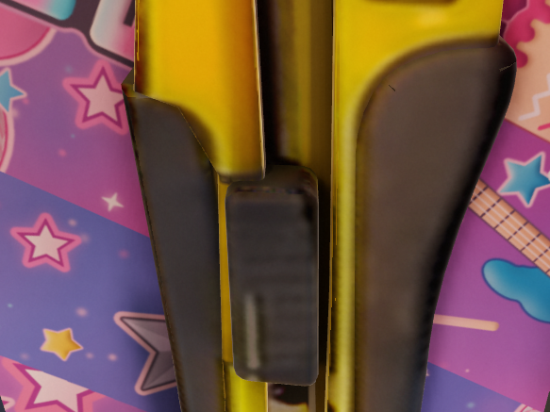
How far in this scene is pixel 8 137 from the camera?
112 mm

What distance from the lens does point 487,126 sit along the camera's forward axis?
89mm

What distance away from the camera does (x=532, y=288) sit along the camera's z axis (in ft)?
0.40

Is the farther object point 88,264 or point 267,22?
point 88,264

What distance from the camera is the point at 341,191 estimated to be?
0.09m

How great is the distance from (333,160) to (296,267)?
0.049 ft

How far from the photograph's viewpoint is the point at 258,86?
8.9cm

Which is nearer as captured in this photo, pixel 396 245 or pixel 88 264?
pixel 396 245

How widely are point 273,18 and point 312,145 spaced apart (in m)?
0.02

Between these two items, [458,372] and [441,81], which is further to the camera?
[458,372]

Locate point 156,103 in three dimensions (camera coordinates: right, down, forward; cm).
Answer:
(-1.5, -1.3, 9.1)

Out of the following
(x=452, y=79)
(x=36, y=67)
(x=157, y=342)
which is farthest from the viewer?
(x=157, y=342)

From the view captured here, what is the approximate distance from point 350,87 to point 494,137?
20 mm

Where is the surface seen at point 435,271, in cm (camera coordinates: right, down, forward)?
(2.2, 0.9, 9.9)

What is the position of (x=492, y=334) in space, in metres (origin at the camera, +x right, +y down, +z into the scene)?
(0.038, 0.023, 0.126)

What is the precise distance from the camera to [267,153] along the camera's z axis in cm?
9.8

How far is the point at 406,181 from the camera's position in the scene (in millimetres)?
92

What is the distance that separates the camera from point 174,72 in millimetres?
88

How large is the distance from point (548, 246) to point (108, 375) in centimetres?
8.1

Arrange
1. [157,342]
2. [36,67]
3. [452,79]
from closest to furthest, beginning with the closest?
[452,79]
[36,67]
[157,342]

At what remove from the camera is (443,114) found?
0.09 meters
